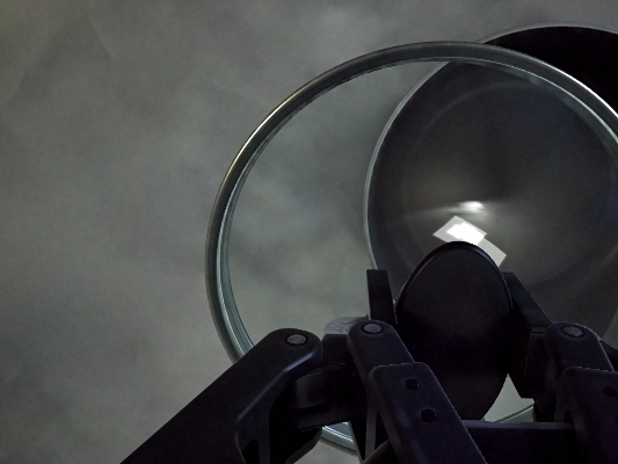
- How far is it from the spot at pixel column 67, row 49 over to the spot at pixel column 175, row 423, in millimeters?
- Around 306 mm, point to point.
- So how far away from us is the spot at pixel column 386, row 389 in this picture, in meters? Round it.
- Roughly 0.09 m.
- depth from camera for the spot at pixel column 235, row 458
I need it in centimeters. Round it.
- The spot at pixel column 235, row 458 sits about 8 cm away.
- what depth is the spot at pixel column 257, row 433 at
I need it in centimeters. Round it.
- Estimated at 10 cm.
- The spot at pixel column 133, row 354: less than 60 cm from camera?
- yep
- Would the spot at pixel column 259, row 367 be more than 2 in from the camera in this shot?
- yep
